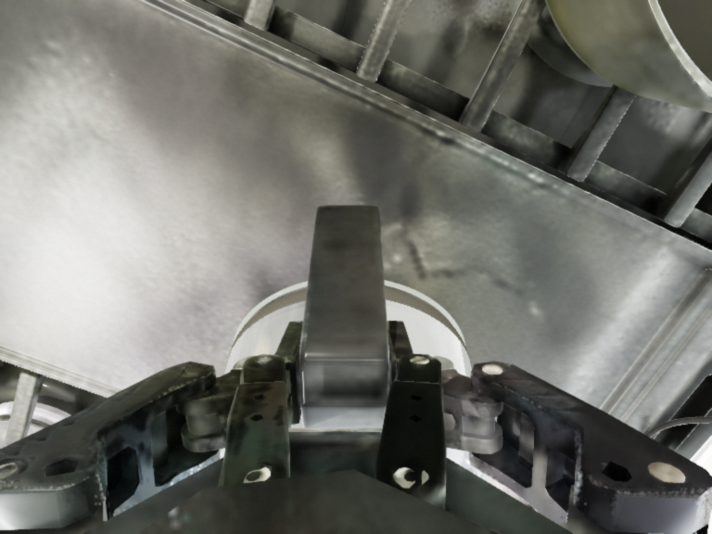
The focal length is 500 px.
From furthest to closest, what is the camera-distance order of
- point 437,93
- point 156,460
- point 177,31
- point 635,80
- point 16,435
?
point 16,435 → point 437,93 → point 177,31 → point 635,80 → point 156,460

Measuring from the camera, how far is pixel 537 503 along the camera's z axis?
11.8 centimetres

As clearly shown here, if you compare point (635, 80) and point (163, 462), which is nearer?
point (163, 462)

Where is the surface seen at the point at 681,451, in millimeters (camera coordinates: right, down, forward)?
(207, 117, 320)

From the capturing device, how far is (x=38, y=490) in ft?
0.282

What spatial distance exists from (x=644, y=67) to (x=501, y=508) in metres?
0.155

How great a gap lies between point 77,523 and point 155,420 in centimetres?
3.7

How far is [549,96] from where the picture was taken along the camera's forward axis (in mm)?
307

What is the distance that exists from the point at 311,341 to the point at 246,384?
0.101 ft

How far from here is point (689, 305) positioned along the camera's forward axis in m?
0.286

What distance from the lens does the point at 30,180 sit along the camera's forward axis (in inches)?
10.46

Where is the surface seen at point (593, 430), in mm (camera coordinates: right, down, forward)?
(49, 34, 103)

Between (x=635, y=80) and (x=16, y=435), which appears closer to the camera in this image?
(x=635, y=80)

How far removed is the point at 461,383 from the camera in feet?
0.453

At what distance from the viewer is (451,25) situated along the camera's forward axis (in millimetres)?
293

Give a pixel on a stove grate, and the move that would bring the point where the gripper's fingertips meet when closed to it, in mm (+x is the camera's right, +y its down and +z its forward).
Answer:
(460, 108), offset (58, -113, 79)

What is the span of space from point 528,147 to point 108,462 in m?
0.241

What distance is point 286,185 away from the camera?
0.265 m

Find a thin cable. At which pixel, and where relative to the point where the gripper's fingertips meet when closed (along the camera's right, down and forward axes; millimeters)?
(673, 422), offset (190, 61, 111)
